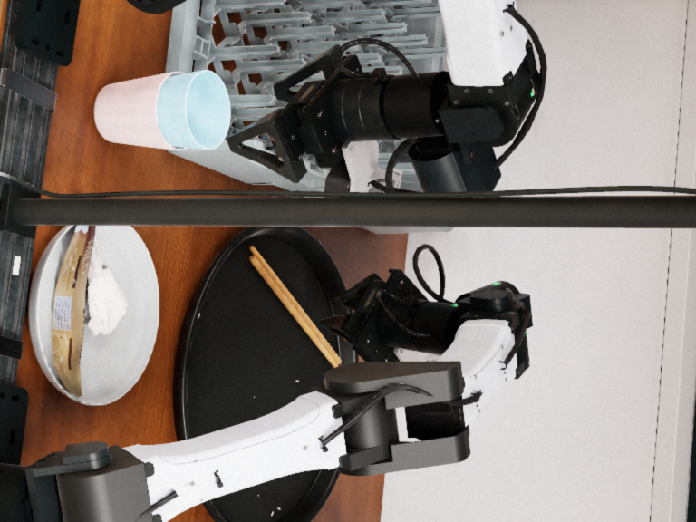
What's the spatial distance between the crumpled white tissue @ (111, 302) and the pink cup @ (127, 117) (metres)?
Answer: 0.2
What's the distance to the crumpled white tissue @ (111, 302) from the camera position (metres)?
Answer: 1.7
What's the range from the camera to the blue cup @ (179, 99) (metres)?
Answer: 1.6
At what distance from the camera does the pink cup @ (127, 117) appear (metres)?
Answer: 1.6
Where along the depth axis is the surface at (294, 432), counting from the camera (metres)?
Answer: 1.5
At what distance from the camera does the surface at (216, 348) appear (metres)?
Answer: 1.9
